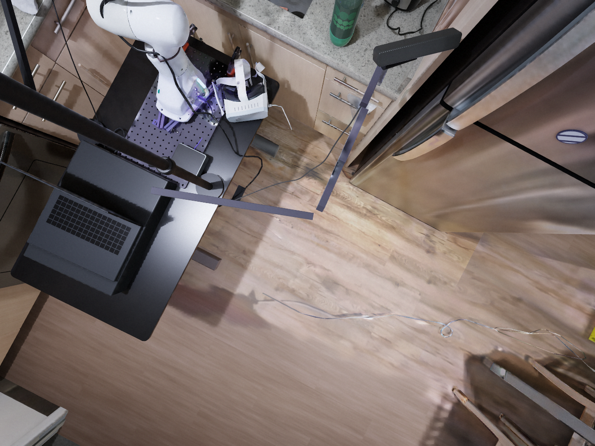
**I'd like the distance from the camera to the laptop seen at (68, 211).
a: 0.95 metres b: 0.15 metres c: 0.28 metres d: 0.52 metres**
a

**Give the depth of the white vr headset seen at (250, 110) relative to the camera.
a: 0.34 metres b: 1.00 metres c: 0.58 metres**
b

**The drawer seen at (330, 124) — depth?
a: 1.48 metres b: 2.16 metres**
a

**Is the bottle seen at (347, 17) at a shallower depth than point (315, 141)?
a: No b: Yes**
b

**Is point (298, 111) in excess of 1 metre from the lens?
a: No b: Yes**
b

